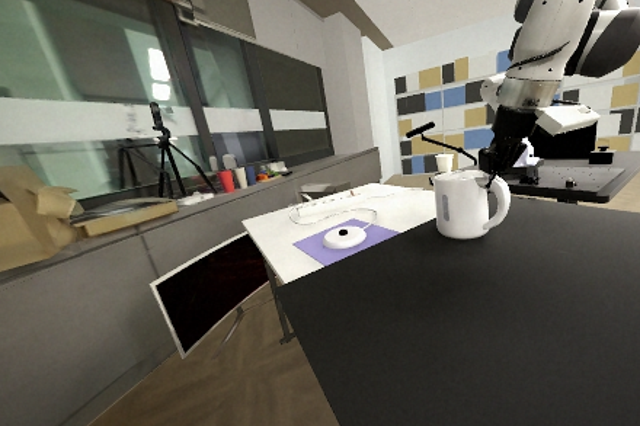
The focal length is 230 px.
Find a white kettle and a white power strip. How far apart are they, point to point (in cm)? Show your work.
White kettle: pixel (470, 218), depth ≈ 56.6 cm
White power strip: pixel (344, 199), depth ≈ 104.6 cm
Difference in the image plane ≈ 33.6 cm
Depth difference = 104.6 - 56.6 = 48.0 cm
Total distance = √(difference in the image plane² + depth difference²) = √(33.6² + 48.0²) = 58.6 cm
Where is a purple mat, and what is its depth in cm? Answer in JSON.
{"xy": [320, 252], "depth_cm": 65.8}
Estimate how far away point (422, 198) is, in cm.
102.1
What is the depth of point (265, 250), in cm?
72.6
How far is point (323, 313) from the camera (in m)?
0.409
